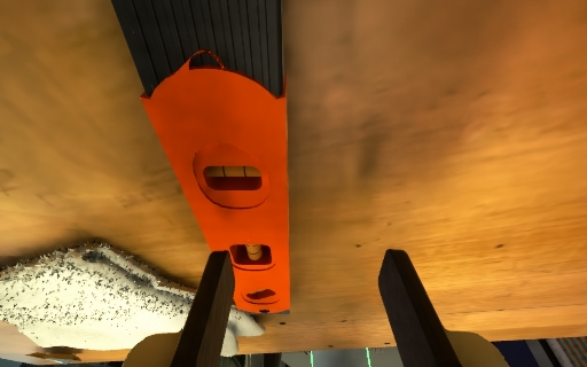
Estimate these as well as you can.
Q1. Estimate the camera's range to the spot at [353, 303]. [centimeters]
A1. The spot at [353, 303] sits about 23.9 cm away.

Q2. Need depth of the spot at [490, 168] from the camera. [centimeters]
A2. 11.4 cm from the camera.

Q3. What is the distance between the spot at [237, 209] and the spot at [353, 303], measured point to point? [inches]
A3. Close to 7.4 in.

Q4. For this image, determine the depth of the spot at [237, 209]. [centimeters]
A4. Around 10.6 cm.

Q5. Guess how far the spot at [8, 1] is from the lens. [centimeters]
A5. 6.9 cm from the camera.

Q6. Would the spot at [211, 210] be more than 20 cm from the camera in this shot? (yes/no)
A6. no

